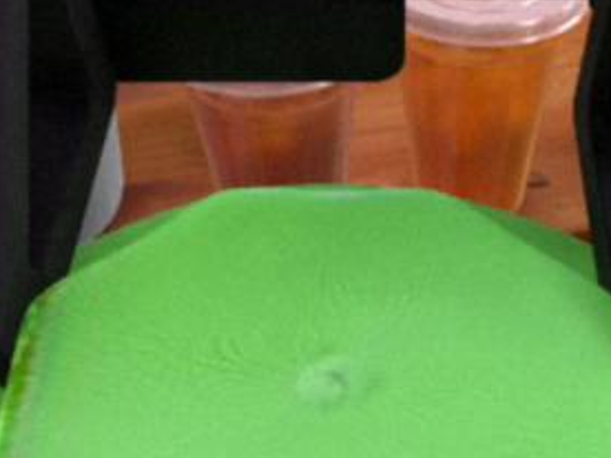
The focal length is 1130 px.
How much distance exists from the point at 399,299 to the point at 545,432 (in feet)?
0.086

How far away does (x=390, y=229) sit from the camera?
0.494 ft

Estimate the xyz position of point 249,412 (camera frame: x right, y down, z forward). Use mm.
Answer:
(-6, 21, 128)

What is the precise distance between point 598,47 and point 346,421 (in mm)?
79

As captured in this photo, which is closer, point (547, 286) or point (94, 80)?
point (547, 286)

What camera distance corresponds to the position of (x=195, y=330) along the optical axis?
13.8 centimetres

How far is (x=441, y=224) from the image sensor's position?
151 millimetres

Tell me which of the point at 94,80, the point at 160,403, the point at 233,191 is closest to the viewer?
the point at 160,403

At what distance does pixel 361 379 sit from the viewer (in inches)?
5.17

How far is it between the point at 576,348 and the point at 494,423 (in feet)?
0.052

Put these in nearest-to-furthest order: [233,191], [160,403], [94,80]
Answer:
[160,403] < [233,191] < [94,80]

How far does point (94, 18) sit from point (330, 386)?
8.8 cm

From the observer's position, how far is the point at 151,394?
131mm

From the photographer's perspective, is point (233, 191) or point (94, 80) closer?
point (233, 191)

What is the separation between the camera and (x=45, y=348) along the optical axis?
0.137 metres

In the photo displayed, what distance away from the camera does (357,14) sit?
0.624 ft

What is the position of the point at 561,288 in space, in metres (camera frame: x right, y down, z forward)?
(0.032, 0.008, 0.141)

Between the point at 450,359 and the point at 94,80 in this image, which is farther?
the point at 94,80

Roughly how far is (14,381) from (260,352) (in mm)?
29

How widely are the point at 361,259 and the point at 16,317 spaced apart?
0.143 feet

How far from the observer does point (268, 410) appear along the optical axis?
128 mm

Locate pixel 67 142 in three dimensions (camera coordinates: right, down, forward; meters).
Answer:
(-0.036, -0.013, 0.175)

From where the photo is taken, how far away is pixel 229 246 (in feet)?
0.490
